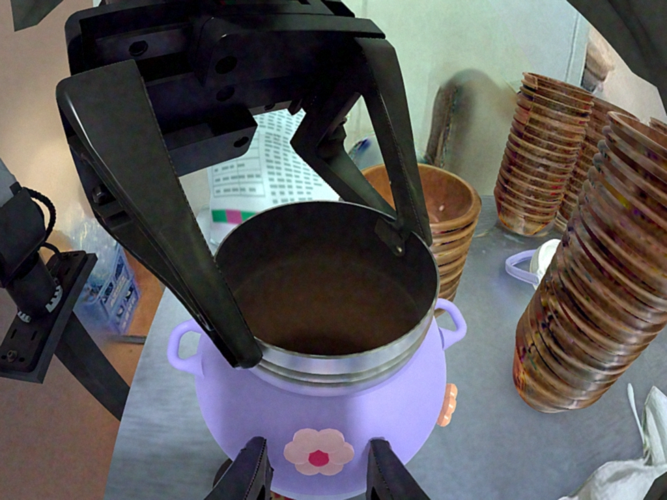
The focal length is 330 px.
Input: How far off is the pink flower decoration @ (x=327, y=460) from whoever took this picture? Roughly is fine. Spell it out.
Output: Three inches
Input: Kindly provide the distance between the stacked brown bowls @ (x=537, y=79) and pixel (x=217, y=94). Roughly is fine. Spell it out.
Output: Seventeen inches
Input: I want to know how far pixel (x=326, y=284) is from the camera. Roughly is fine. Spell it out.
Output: Seven inches
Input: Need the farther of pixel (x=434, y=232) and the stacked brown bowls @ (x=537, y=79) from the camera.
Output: The stacked brown bowls @ (x=537, y=79)
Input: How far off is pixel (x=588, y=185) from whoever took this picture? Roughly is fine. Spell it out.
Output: Seven inches
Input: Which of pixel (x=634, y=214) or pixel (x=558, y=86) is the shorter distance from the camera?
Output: Pixel (x=634, y=214)
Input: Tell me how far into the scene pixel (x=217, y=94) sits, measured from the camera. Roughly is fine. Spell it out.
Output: Four inches
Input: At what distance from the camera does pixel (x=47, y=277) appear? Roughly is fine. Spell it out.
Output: Twelve inches
